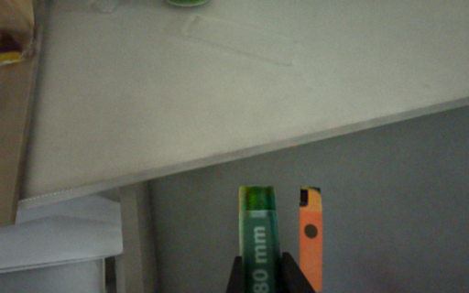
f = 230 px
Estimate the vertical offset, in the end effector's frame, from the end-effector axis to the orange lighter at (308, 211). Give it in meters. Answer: down 0.030
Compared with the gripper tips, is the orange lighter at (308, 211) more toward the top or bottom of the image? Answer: top
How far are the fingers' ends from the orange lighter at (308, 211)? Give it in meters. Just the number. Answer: 0.085
